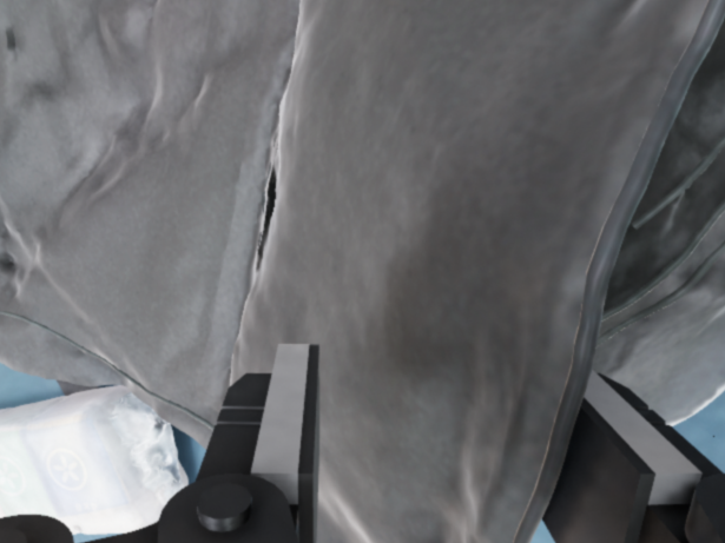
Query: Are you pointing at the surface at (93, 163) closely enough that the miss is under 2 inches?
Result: no
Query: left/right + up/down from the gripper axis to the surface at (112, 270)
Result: 4.4 inches left; 1.0 inches down
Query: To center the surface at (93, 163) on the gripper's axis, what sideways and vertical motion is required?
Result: 4.9 inches left; 0.7 inches up
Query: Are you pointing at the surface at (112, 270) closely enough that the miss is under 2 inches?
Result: no
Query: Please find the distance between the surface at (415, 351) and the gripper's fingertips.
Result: 0.6 inches
